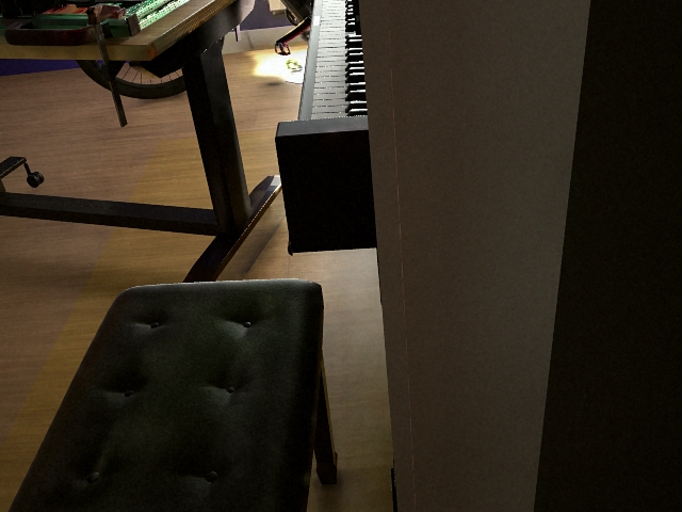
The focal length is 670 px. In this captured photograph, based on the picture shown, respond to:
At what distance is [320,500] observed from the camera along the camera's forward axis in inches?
51.08

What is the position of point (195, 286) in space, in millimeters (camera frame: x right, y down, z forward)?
(-236, 49, 1078)

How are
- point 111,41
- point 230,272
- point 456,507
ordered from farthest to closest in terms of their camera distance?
point 230,272, point 111,41, point 456,507

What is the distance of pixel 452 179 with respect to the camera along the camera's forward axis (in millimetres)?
462

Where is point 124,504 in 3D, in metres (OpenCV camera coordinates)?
(-0.244, 0.279, 0.747)

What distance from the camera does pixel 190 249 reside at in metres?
2.08

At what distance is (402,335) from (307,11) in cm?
275.2

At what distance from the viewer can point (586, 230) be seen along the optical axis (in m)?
0.48

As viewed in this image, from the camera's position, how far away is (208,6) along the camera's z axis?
1541 mm

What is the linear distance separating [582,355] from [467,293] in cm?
11.2

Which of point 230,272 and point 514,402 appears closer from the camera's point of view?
point 514,402

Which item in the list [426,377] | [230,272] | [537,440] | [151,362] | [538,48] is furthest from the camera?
[230,272]

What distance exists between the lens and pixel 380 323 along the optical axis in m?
1.71

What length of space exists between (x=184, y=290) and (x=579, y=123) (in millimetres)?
768

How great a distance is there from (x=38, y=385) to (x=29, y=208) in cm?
68.0

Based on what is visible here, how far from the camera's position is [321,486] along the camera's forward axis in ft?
4.34

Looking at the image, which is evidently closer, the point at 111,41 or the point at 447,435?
the point at 447,435

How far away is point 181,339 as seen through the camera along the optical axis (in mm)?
967

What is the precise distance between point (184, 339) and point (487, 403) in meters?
0.52

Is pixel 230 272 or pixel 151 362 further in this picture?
pixel 230 272

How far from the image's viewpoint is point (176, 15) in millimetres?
1484

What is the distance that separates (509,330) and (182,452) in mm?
453

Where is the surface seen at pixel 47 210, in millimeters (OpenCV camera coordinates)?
(-912, -141, 2054)
